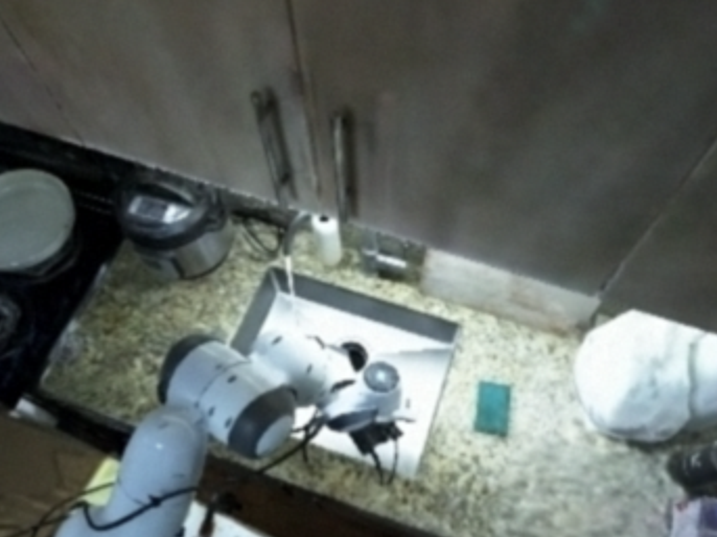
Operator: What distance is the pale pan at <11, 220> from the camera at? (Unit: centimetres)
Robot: about 152 cm
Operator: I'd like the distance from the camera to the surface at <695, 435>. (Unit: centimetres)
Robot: about 127 cm
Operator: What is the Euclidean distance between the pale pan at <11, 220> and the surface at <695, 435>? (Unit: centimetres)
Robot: about 173 cm
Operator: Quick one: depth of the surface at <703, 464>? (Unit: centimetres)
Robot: about 113 cm
